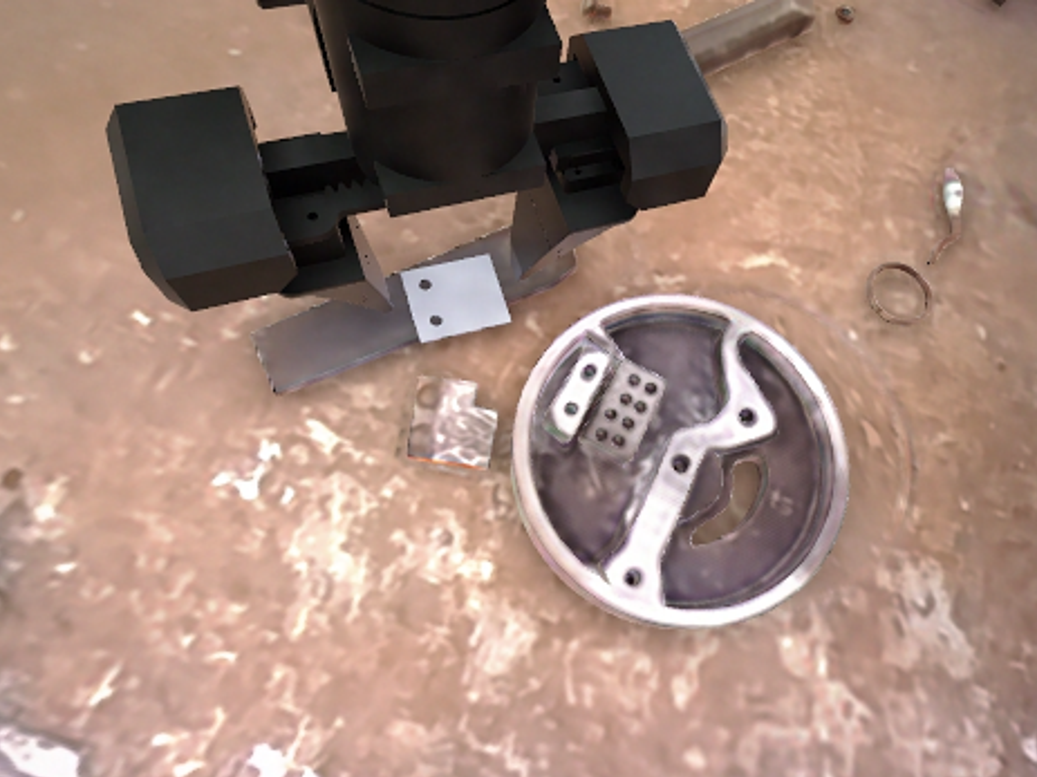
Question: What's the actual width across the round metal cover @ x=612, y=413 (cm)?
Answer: About 14.9 cm.

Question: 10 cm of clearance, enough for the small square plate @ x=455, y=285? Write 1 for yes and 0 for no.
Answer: 1

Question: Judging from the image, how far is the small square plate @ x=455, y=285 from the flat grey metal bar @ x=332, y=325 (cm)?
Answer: About 5.8 cm.

